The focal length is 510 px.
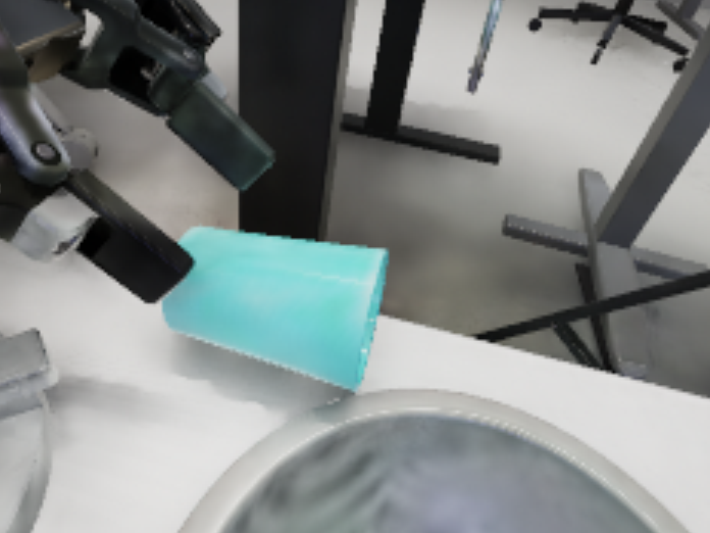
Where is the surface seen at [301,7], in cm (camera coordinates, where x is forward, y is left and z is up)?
(35.6, 3.9, 18.1)

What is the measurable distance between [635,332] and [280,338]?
83.3 centimetres

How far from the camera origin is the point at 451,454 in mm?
184

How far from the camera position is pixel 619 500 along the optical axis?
0.16 meters

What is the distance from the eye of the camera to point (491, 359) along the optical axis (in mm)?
200

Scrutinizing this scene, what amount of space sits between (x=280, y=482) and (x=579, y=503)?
99 millimetres

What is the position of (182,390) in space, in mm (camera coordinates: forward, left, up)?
(168, 59, -41)

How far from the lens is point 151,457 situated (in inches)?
5.89

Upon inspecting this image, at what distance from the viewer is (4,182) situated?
11.4 centimetres

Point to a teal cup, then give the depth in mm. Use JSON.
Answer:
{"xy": [335, 310], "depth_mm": 151}

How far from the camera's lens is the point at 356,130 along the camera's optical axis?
128.1 cm

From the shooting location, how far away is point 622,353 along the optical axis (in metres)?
0.81

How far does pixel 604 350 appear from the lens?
2.774 ft
